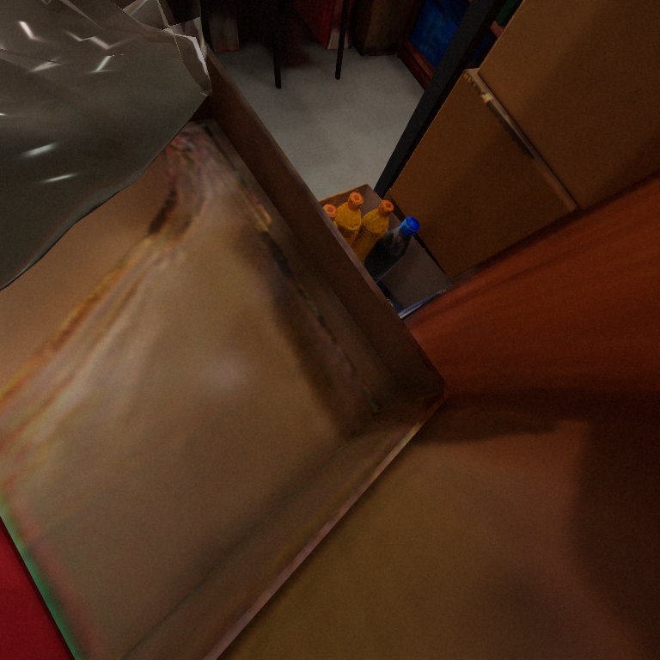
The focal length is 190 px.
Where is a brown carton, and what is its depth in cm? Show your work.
Position in the image: (473, 149)
Edges: (429, 125), (514, 244)
Span in the image = sqrt((514 - 429)^2 + (244 - 125)^2) = 146 px
Real span ≈ 30.1 cm
Distance = focal length * real span / span in the image = 190 * 30.1 / 146 = 39.2 cm
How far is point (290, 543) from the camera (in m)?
0.078
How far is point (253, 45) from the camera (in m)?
0.885
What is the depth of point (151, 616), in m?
0.084
